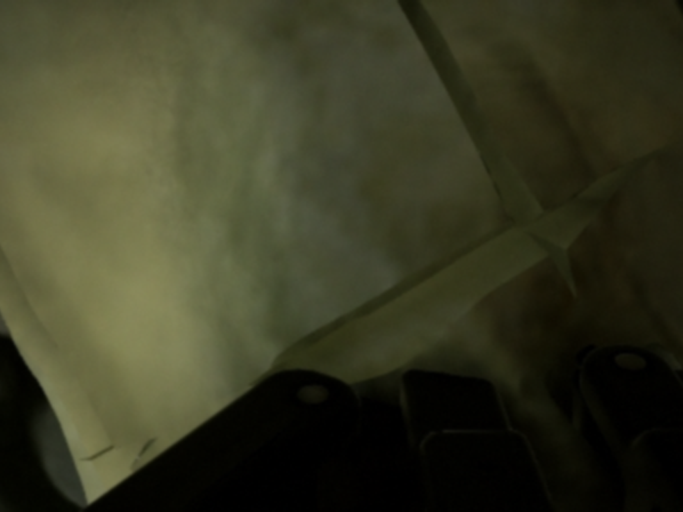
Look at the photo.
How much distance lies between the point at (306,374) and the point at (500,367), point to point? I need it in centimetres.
I get 2.5 centimetres.

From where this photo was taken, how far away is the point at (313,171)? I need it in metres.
Close to 0.133 metres.

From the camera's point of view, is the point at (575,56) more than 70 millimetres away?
yes

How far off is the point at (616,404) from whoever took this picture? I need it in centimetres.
Its depth is about 11.8 centimetres.

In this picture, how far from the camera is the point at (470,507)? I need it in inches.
I'd estimate 3.6 inches.

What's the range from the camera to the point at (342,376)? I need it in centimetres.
It's about 13.5 centimetres away.

